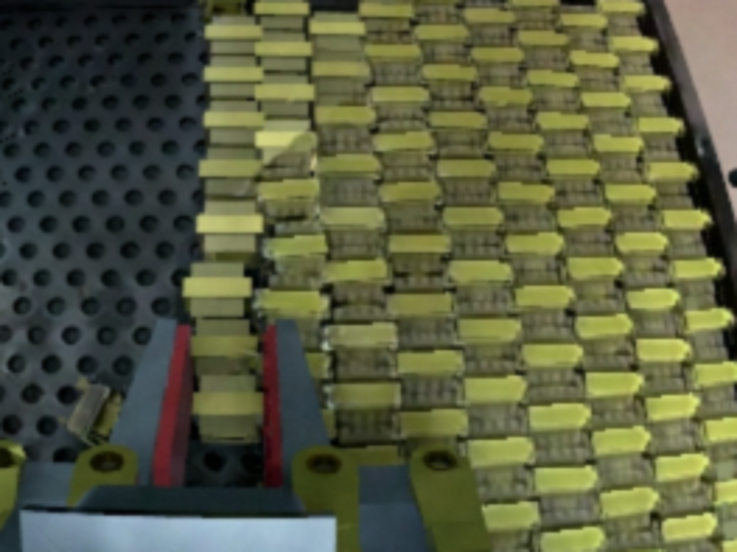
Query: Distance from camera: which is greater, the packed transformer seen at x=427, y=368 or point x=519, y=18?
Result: Point x=519, y=18.
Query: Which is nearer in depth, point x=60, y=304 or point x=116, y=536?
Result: Point x=116, y=536.
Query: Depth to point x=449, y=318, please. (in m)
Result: 0.221 metres.
